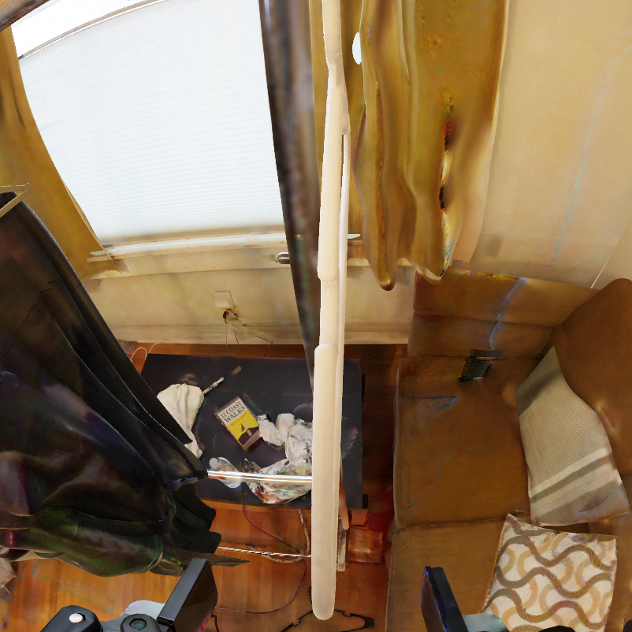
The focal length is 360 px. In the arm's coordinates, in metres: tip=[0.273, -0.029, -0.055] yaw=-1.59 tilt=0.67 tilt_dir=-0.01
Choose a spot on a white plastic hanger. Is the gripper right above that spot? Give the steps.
White plastic hanger: pixel (332, 298)
Going straight down, the gripper lands at: (319, 573)
Offset right in the image ~ 0.007 m
Offset up in the image ~ 0.089 m
Image right, in the arm's axes = (cos(yaw), sin(yaw)) = (cos(-1.59), sin(-1.59)) = (-0.019, -1.000)
Image up, in the arm's axes = (-sin(yaw), cos(yaw)) = (1.000, -0.019)
Move = offset right * image right + offset up * image up = 0.007 * (-0.019, -1.000) + 0.089 * (1.000, -0.019) = (0.089, -0.009) m
New position = tip + move = (0.273, -0.029) + (0.089, -0.009) = (0.362, -0.038) m
Distance to move = sqrt(0.089**2 + (-0.009)**2) = 0.089 m
Lined up (within 0.02 m)? 0.089 >= 0.02, so no
